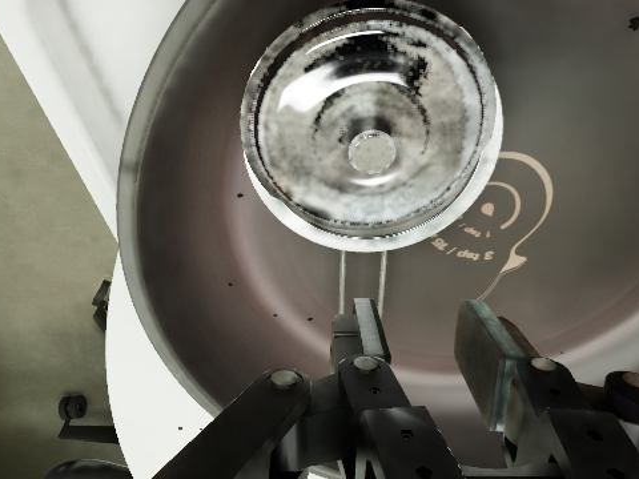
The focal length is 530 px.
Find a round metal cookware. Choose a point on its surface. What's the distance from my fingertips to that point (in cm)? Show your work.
Where the fingertips would meet: pixel (413, 327), depth ≈ 16.7 cm
Round metal cookware: pixel (402, 147), depth ≈ 19.8 cm
Ahead = object depth - fingertip depth = 19.8 - 16.7 = 3.1 cm
Right of the fingertips ≈ 0.1 cm
Down from the fingertips ≈ -6.3 cm
Distance = √(ahead² + right² + down²) = √(3.1² + 0.1² + (-6.3)²) = 7.0 cm
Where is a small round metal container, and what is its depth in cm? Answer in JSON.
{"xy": [398, 234], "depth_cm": 23.1}
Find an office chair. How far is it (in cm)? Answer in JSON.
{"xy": [67, 406], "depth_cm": 138.8}
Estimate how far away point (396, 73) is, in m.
0.179
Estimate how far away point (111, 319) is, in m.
0.303
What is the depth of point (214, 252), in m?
0.256
